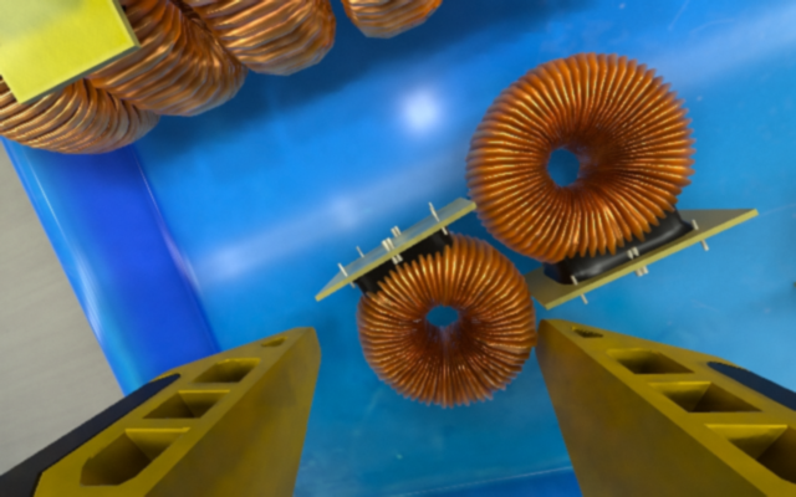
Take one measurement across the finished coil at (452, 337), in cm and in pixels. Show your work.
True size ≈ 5.7 cm
Edge pixels: (387, 238), (492, 396)
Apparent size = √((492 − 387)² + (396 − 238)²) = 190 px
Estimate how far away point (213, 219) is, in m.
0.115
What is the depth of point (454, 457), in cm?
12.1
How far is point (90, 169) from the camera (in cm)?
10.4
